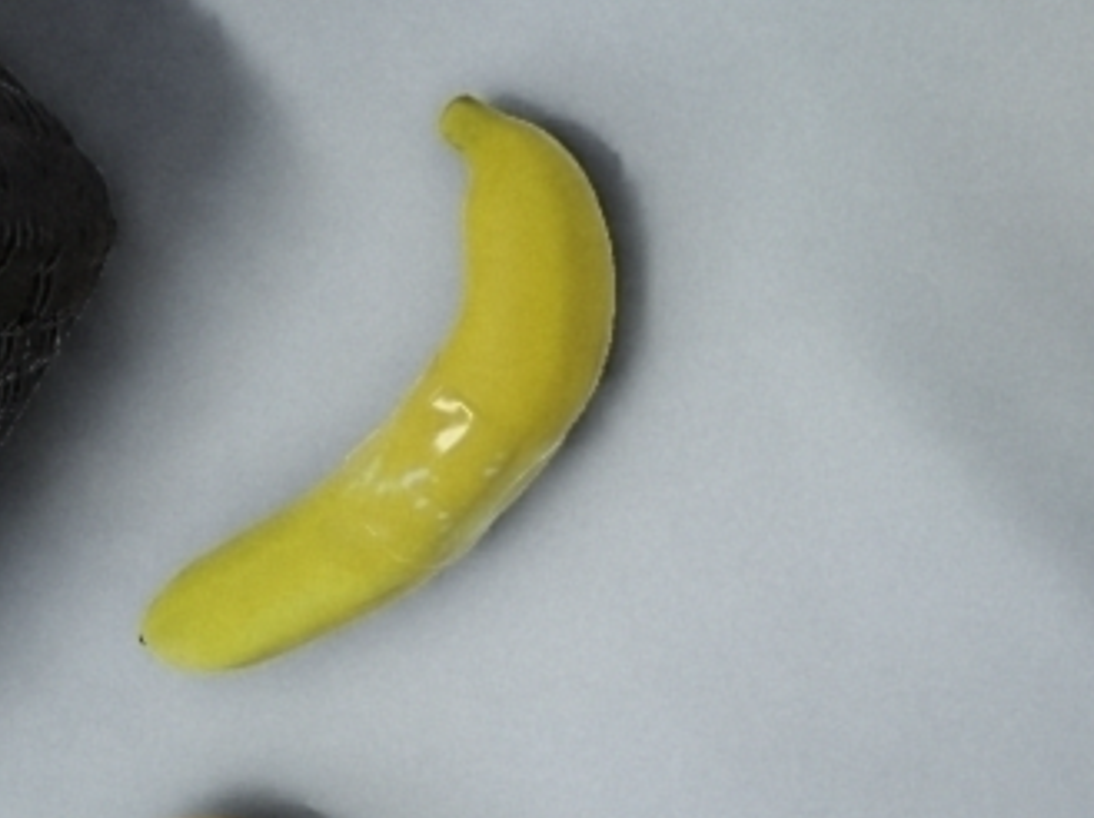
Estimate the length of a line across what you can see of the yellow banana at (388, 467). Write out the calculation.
Real size ≈ 14.6 cm
Endpoints: (276, 658), (572, 159)
Size in the image = √((572 − 276)² + (658 − 159)²) = 580 px
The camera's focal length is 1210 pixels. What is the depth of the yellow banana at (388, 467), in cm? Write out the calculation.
Depth = focal length × real size / size in the image = 1210 × 14.6 / 580 = 30.5 cm
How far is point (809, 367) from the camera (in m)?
0.280
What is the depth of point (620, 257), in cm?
29.1
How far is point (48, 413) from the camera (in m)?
0.357
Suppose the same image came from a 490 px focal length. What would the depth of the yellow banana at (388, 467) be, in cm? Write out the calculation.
Depth = focal length × real size / size in the image = 490 × 14.6 / 580 = 12.3 cm
